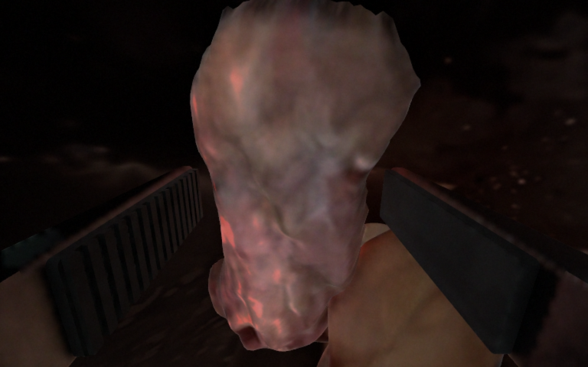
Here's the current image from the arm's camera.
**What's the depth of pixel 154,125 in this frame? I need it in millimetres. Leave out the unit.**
136

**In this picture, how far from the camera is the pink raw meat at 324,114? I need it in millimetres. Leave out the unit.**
81

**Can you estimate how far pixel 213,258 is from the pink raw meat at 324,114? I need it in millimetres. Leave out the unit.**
152

